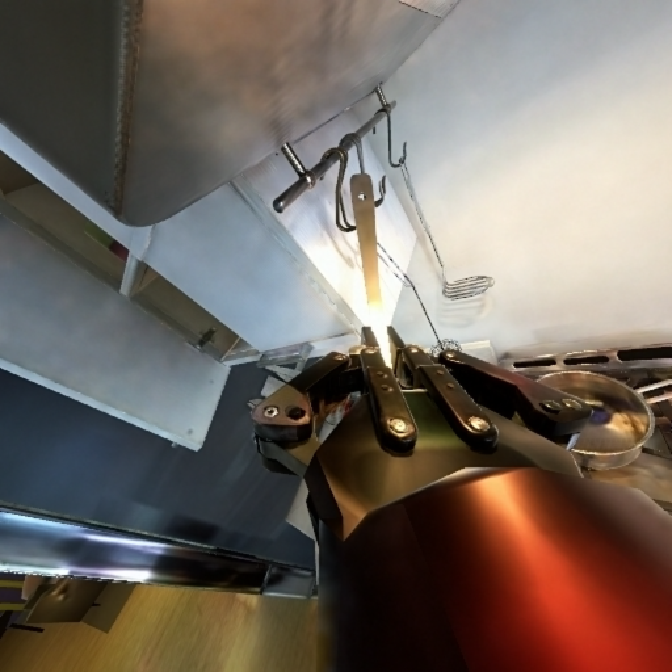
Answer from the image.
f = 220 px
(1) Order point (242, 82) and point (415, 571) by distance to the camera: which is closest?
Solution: point (415, 571)
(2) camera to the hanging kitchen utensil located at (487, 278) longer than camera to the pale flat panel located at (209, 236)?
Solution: Yes
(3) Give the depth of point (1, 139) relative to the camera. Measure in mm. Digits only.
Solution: 296
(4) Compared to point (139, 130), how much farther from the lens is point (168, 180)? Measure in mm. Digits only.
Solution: 28
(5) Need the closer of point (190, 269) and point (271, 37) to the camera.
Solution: point (271, 37)
